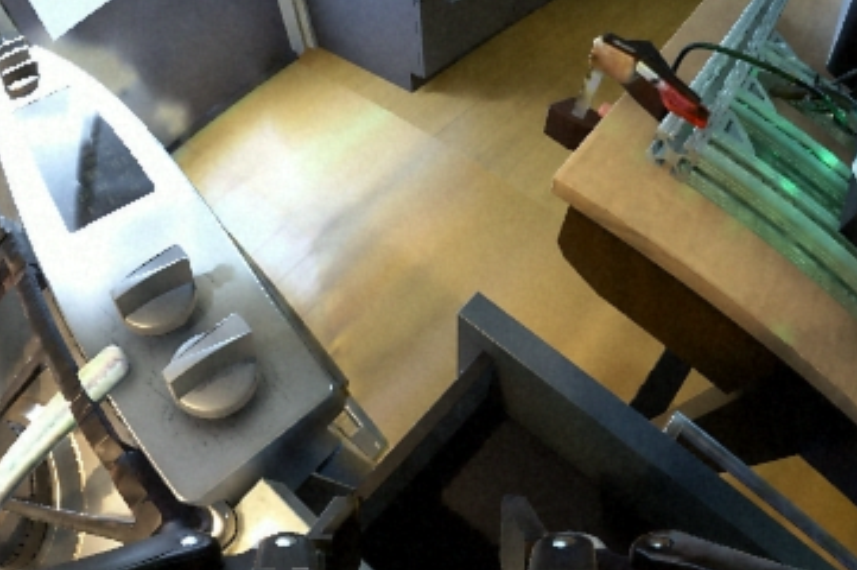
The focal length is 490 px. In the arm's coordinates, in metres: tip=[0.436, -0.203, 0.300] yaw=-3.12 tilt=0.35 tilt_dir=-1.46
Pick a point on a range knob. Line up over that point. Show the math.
Range knob: at (212, 359)
Spot straight below the gripper: (446, 520)
Offset right in the image: about -0.114 m
Offset up in the image: about 0.072 m
Image right, in the arm's axes = (cos(yaw), sin(yaw)) = (cos(-3.12), sin(-3.12)) = (-1.000, -0.022)
Image up, in the arm's axes = (-sin(yaw), cos(yaw)) = (0.022, -1.000)
Move = offset right * image right + offset up * image up = -0.114 * (-1.000, -0.022) + 0.072 * (0.022, -1.000) = (0.116, -0.069) m
Goal = tip + move = (0.436, -0.203) + (0.116, -0.069) = (0.552, -0.272) m
Distance to move = sqrt(0.116^2 + (-0.069)^2) = 0.135 m
Already lined up (within 0.02 m)? 0.135 >= 0.02, so no
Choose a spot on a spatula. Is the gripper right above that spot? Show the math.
Spatula: at (3, 480)
Spot straight below the gripper: (446, 520)
Offset right in the image: about -0.249 m
Offset up in the image: about -0.012 m, ignoring height (the point only appears above the landing spot because of the viewpoint)
Image right, in the arm's axes = (cos(yaw), sin(yaw)) = (cos(-3.12), sin(-3.12)) = (-1.000, -0.022)
Image up, in the arm's axes = (-sin(yaw), cos(yaw)) = (0.022, -1.000)
Move = offset right * image right + offset up * image up = -0.249 * (-1.000, -0.022) + (-0.012) * (0.022, -1.000) = (0.249, 0.017) m
Goal = tip + move = (0.436, -0.203) + (0.249, 0.017) = (0.685, -0.186) m
Distance to move = sqrt(0.249^2 + 0.017^2) = 0.250 m
Lined up (within 0.02 m)? 0.250 >= 0.02, so no
